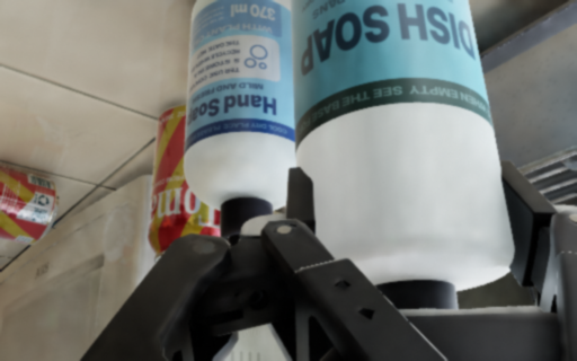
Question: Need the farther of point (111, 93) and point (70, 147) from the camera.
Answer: point (70, 147)

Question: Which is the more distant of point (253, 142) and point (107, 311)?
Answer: point (107, 311)

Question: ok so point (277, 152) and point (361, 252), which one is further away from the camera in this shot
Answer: point (277, 152)

